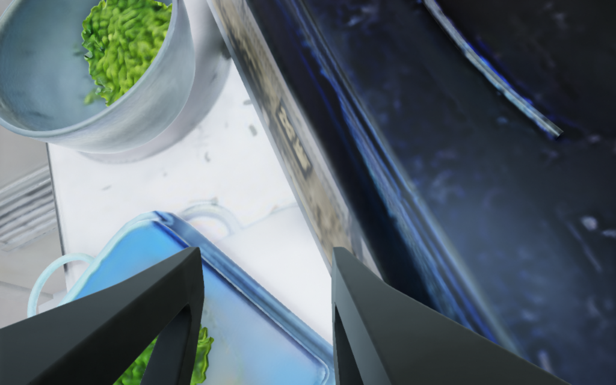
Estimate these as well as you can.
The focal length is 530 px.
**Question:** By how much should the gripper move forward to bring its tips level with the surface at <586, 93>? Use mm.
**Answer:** 95 mm

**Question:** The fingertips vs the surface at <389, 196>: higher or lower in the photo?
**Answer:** Lower

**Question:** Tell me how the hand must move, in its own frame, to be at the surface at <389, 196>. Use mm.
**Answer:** 43 mm to the right, 25 mm down, 87 mm forward

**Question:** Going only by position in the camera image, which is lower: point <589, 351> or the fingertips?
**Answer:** Point <589, 351>

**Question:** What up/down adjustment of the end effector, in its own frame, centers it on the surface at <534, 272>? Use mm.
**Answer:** 36 mm down

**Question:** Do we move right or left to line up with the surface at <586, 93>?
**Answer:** Right

